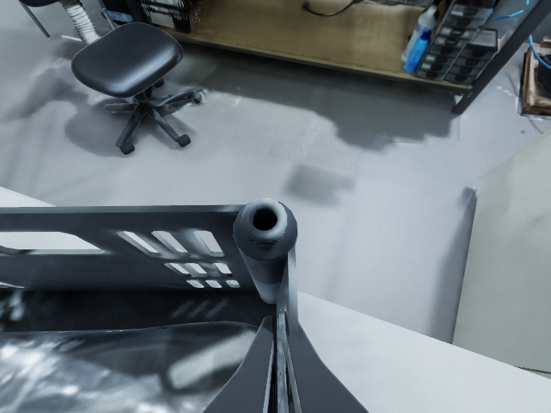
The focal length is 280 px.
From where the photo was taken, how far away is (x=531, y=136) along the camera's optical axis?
4.633 ft

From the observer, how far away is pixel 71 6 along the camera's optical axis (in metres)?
1.115

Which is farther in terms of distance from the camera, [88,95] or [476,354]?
[88,95]

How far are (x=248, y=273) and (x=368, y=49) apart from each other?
1589 mm

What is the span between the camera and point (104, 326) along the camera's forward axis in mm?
234

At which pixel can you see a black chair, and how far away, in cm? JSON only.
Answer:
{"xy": [127, 68], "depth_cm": 109.6}

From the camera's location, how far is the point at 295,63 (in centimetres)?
162.5

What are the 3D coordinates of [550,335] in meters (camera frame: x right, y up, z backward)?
(0.637, -0.299, -0.686)

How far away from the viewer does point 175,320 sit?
0.236 meters

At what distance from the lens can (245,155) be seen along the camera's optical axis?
137.3 cm

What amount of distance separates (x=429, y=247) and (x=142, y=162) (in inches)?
53.51

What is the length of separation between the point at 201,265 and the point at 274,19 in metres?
1.739

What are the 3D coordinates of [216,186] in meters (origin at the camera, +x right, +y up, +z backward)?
(-0.276, 0.095, -1.307)

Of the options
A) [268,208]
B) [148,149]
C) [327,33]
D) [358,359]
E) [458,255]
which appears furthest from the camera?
[327,33]

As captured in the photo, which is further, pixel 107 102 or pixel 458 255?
pixel 107 102

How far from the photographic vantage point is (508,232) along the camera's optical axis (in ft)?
3.180

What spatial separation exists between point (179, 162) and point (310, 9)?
113.8cm

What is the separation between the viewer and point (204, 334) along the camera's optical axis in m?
0.132
